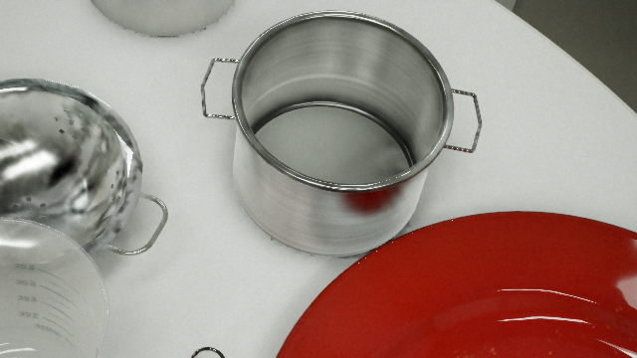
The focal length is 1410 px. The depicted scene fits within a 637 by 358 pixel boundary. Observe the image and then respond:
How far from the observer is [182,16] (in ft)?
2.286

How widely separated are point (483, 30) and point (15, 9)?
0.239 metres

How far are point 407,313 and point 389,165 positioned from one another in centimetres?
8.8

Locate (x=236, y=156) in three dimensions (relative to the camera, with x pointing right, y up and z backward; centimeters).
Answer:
(-3.7, 1.0, -64.5)

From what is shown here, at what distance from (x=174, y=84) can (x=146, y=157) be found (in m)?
0.046

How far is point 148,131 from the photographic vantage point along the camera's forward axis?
26.66 inches

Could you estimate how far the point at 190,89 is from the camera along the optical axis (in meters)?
0.694

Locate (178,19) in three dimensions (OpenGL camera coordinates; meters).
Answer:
(-0.069, 0.079, -0.698)

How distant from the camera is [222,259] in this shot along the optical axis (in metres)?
0.644

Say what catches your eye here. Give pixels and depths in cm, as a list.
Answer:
- silver pot (368, 84): 67.9 cm

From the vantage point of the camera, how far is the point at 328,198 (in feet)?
1.986

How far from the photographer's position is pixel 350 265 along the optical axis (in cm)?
65.0

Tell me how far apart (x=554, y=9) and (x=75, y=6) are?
1.096 metres

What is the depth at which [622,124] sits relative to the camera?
71.2 centimetres

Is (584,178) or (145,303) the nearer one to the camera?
(145,303)

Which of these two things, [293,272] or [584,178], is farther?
[584,178]

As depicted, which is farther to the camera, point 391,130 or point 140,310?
point 391,130

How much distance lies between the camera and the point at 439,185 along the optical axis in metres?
0.679
